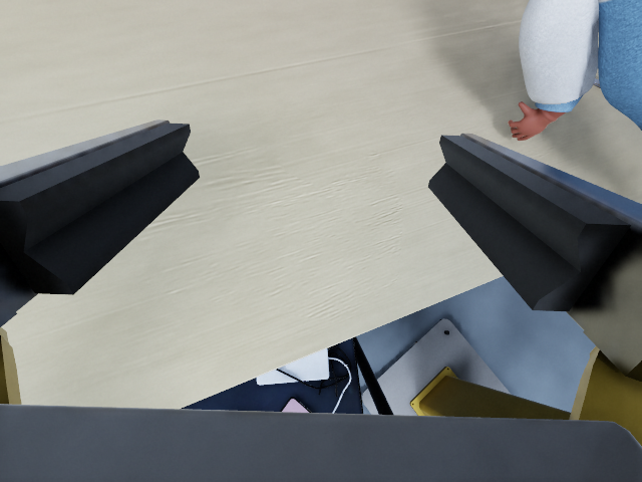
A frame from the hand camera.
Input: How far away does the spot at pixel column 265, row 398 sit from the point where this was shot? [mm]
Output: 580 mm
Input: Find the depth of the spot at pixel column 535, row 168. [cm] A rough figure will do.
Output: 7 cm
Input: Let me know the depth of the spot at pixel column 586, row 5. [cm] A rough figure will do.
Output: 27 cm
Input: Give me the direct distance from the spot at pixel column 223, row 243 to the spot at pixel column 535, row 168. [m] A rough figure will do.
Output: 0.33 m
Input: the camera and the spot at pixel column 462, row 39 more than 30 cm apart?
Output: yes
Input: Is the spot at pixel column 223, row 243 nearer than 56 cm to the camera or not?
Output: yes
